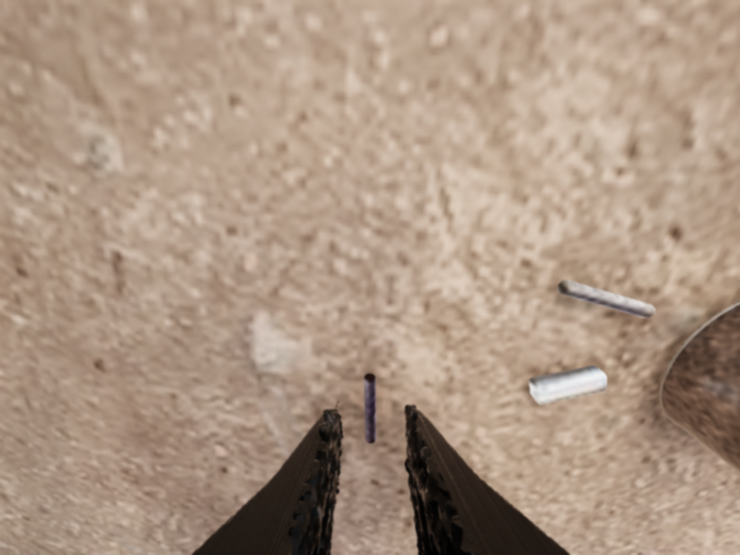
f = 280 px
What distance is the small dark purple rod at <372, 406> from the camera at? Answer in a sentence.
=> The small dark purple rod at <372, 406> appears at a camera distance of 9.6 cm.
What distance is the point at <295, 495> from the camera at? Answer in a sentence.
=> The point at <295, 495> appears at a camera distance of 5.0 cm.
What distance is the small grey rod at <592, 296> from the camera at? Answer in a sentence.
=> The small grey rod at <592, 296> appears at a camera distance of 8.4 cm.
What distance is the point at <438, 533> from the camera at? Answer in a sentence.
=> The point at <438, 533> appears at a camera distance of 5.1 cm.
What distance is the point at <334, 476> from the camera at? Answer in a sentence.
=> The point at <334, 476> appears at a camera distance of 7.7 cm.
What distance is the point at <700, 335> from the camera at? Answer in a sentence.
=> The point at <700, 335> appears at a camera distance of 8.9 cm.
